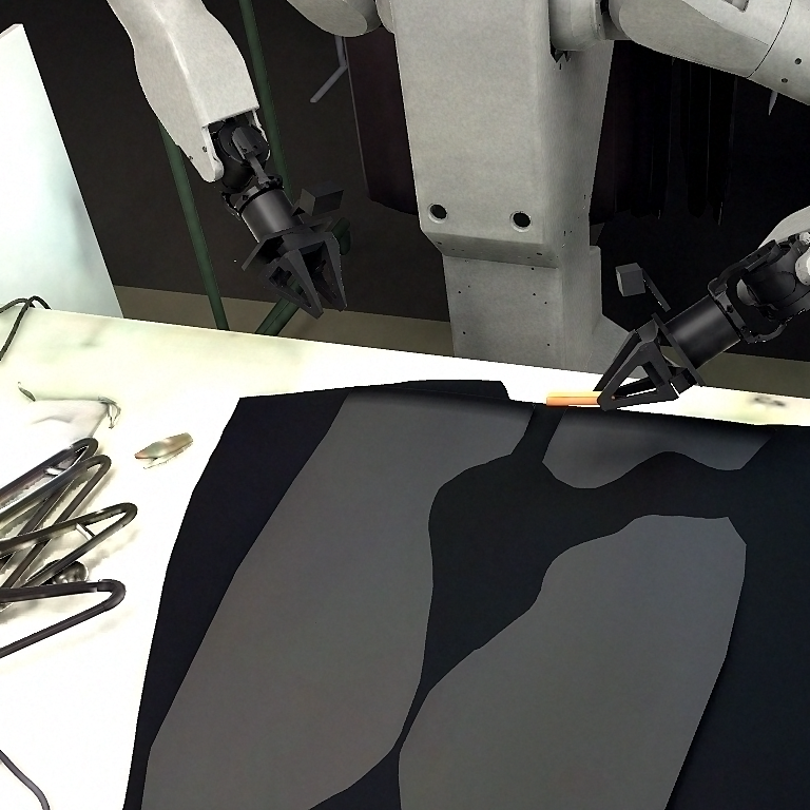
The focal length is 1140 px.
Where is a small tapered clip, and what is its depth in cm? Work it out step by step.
Position in the image: (167, 444)
Opposite edges: (146, 458), (190, 436)
Size in pixels = √((190 - 146)² + (458 - 436)²) = 49 px
Physical size ≈ 6.3 cm
Distance from the camera = focal length × physical size / size in pixels = 1140 × 6.3 / 49 = 146.6 cm
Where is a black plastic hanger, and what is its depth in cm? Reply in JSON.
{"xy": [65, 589], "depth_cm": 123.3}
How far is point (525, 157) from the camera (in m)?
1.455
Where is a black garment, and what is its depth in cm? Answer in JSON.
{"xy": [345, 578], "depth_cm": 118.4}
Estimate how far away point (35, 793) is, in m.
1.083
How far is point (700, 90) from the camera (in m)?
2.147
